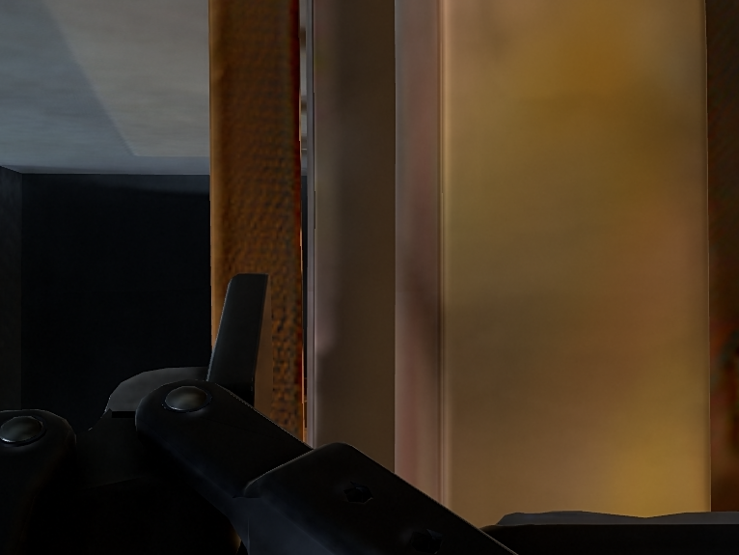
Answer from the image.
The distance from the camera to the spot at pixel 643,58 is 0.146 m.
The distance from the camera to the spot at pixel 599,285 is 0.145 m.
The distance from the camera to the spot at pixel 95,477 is 0.109 m.
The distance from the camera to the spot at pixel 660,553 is 0.094 m.
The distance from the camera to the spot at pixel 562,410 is 0.145 m.
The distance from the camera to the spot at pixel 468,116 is 0.143 m.
